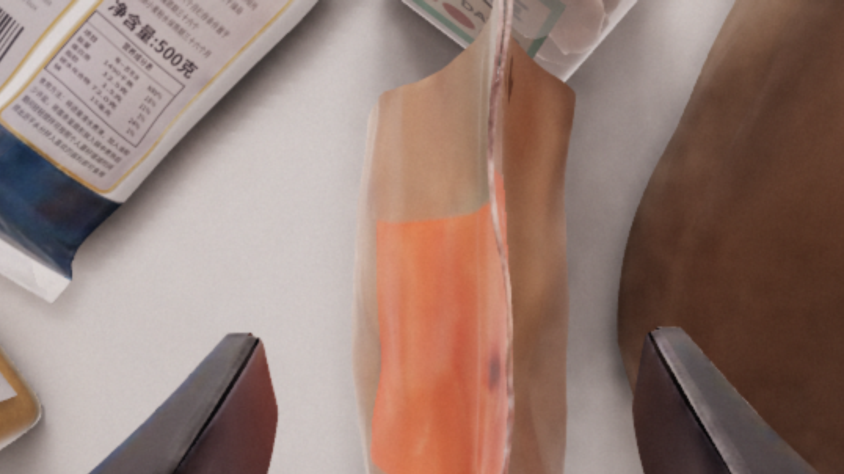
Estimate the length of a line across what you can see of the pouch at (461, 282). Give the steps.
True size ≈ 5.8 cm
Endpoints: (353, 280), (567, 285)
Apparent size = √((567 − 353)² + (285 − 280)²) = 214 px
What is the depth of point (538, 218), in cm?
15.0
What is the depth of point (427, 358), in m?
0.139
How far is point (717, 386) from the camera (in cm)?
9.6
